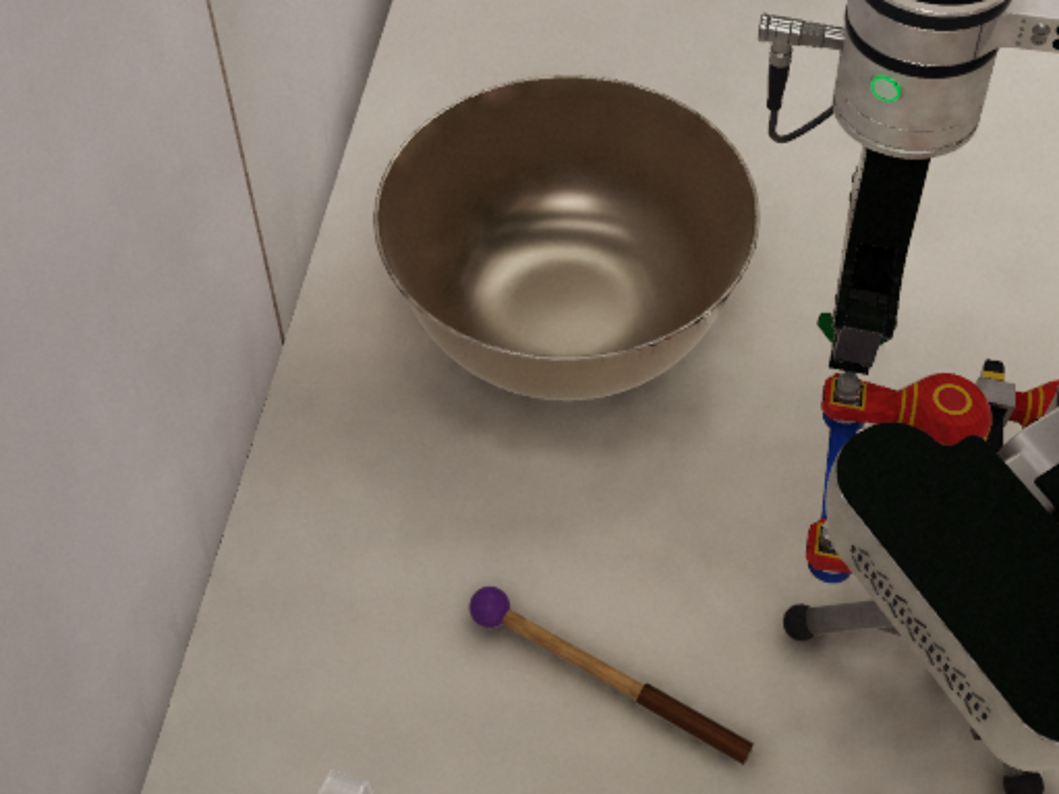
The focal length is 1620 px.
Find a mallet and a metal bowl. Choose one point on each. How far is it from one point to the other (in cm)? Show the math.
Mallet: at (720, 736), depth ≈ 79.6 cm
Metal bowl: at (587, 295), depth ≈ 100.4 cm
Gap across the image ≈ 21.0 cm
Depth gap = 100.4 - 79.6 = 20.8 cm
Total distance = √(gap across the image² + depth gap²) = √(21.0² + 20.8²) = 29.6 cm
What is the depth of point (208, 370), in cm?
84.9
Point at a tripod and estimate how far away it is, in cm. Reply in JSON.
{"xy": [805, 625], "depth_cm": 82.8}
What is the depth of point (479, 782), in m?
0.798
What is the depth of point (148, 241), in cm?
74.4
